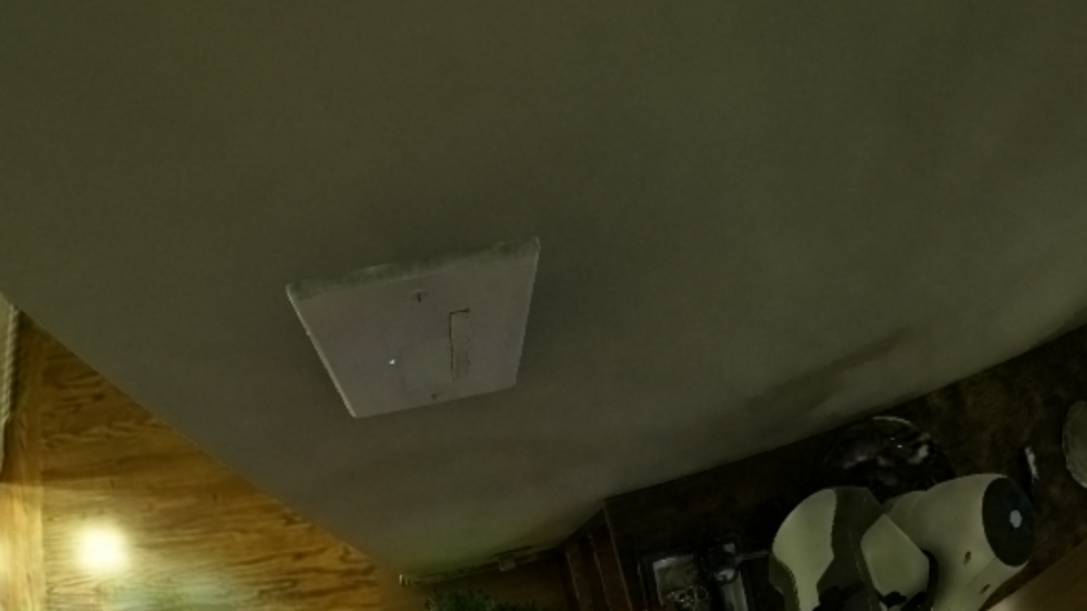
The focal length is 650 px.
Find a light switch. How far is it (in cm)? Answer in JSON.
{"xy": [398, 301], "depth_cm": 21.0}
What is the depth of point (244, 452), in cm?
33.2
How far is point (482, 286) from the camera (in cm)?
21.3
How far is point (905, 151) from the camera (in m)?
0.196
